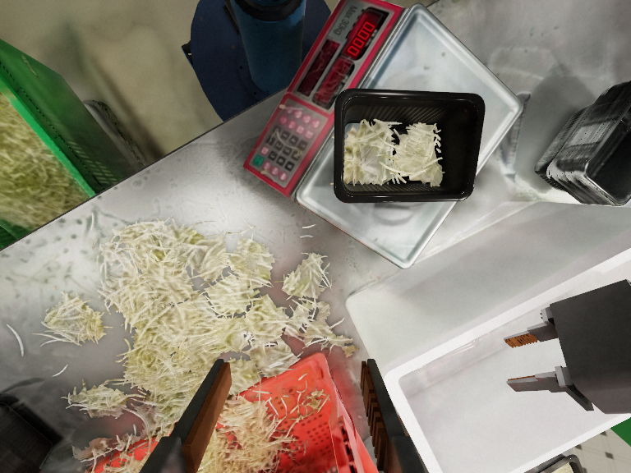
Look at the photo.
Checking point x=416, y=149 against the black plastic tray at x=444, y=107, the one with less depth is the black plastic tray at x=444, y=107.
Measured in 3D, the distance from point x=273, y=383 to point x=89, y=335 is 0.357 m.
The estimated depth of point x=23, y=251 from the camera is 0.394 m.
